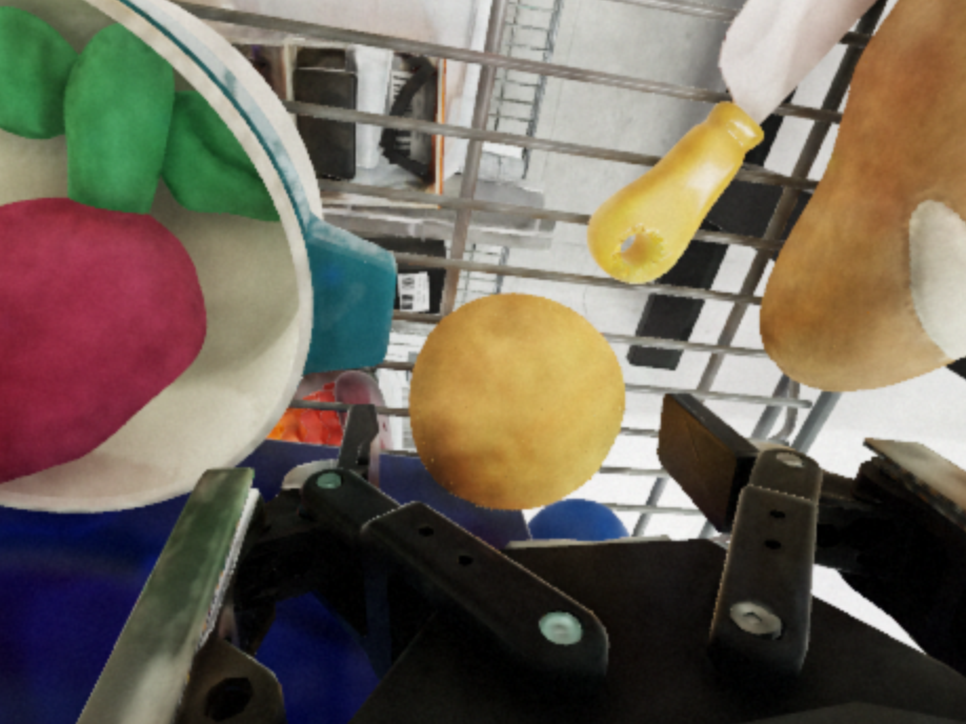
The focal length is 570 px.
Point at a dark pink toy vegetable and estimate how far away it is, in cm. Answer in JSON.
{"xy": [38, 337], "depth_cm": 12.8}
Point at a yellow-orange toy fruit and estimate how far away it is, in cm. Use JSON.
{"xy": [483, 377], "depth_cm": 14.5}
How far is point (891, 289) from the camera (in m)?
0.144
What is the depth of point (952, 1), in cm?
12.6
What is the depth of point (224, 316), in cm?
18.5
